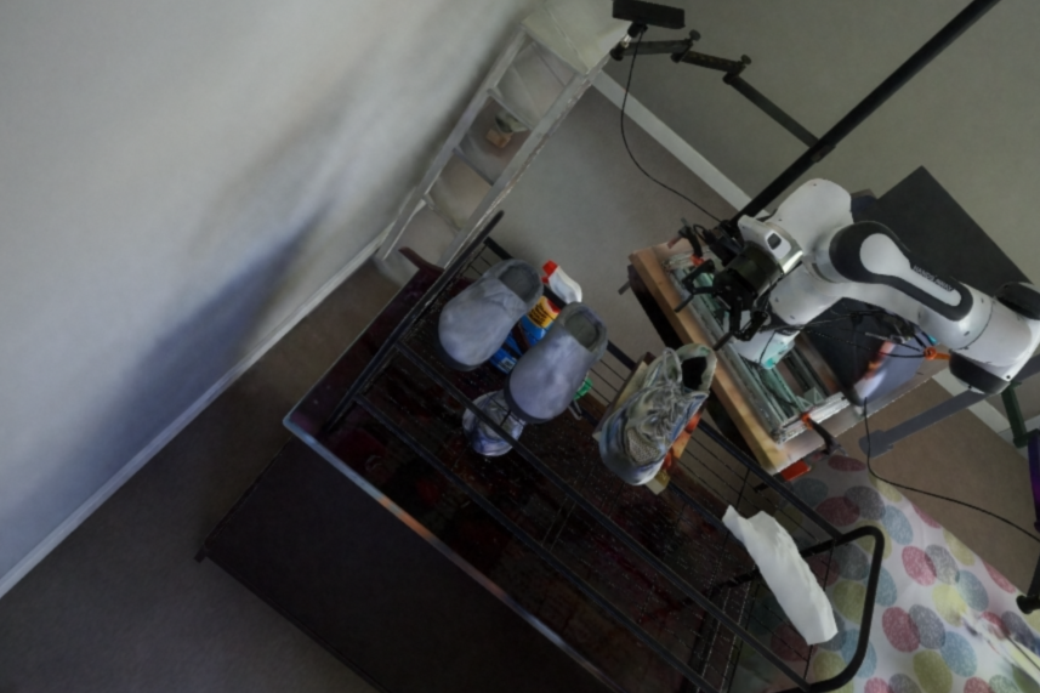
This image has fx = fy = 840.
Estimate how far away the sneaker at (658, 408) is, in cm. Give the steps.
Physical size ≈ 8.8 cm
Endpoints: (635, 393), (685, 426)
Size in the image = √((685 − 635)² + (426 − 393)²) = 60 px
Depth = focal length × physical size / size in the image = 840 × 8.8 / 60 = 123.2 cm
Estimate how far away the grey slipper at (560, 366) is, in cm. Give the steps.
Physical size ≈ 9.1 cm
Endpoints: (534, 344), (580, 384)
Size in the image = √((580 − 534)² + (384 − 344)²) = 61 px
Depth = focal length × physical size / size in the image = 840 × 9.1 / 61 = 125.3 cm
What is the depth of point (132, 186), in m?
0.910
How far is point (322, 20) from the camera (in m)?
1.020
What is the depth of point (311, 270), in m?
2.145
